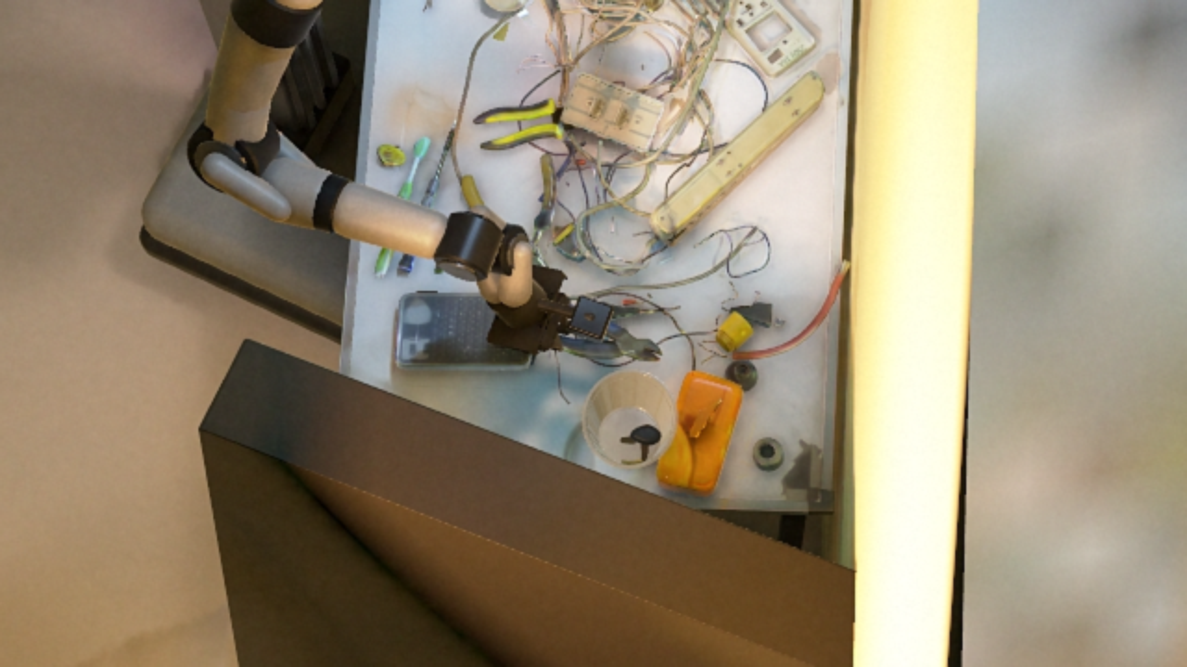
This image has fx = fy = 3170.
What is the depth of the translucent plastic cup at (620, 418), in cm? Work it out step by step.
Physical size ≈ 11.0 cm
Endpoints: (582, 418), (678, 418)
Size in pixels = 678 - 582 = 96 px
Depth = focal length × physical size / size in pixels = 3170 × 11.0 / 96 = 363.2 cm
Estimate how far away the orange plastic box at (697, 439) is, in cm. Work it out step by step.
Physical size ≈ 14.2 cm
Endpoints: (682, 492), (717, 376)
Size in pixels = √((717 - 682)² + (492 - 376)²) = 121 px
Depth = focal length × physical size / size in pixels = 3170 × 14.2 / 121 = 372.0 cm
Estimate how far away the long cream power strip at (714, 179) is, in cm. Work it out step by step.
Physical size ≈ 28.0 cm
Endpoints: (654, 237), (821, 77)
Size in pixels = √((821 - 654)² + (237 - 77)²) = 231 px
Depth = focal length × physical size / size in pixels = 3170 × 28.0 / 231 = 384.2 cm
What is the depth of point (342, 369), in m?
3.734
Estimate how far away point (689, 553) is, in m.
3.210
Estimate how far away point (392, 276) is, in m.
3.770
